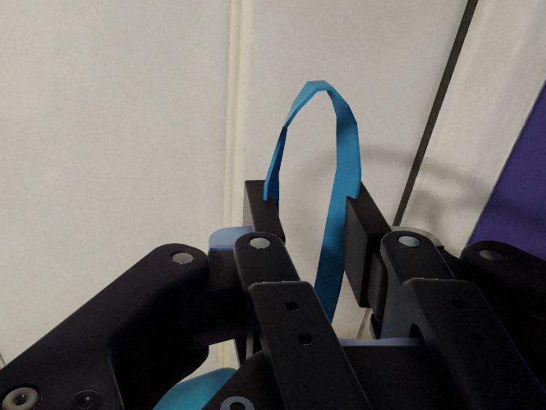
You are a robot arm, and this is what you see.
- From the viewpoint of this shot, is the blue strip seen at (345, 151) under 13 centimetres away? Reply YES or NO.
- NO
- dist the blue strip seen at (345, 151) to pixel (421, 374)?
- 7.4 centimetres
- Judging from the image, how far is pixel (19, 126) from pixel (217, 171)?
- 15.4 centimetres
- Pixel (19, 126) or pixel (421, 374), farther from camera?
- pixel (19, 126)
